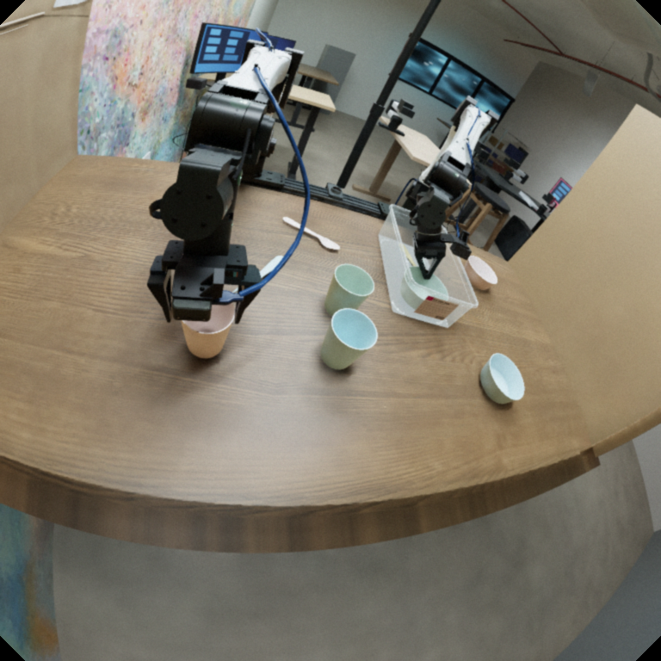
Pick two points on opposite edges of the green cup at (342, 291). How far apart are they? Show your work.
True size: about 9.9 cm
Edge pixels: (326, 308), (363, 271)
Size in pixels = sqrt((363 - 326)^2 + (308 - 271)^2) = 52 px
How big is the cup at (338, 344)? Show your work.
True size: about 10.0 cm
Edge pixels: (323, 360), (367, 316)
Size in pixels = sqrt((367 - 323)^2 + (360 - 316)^2) = 62 px
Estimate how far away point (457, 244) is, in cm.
62.8
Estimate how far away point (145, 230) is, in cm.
53.6
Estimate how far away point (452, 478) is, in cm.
46.3
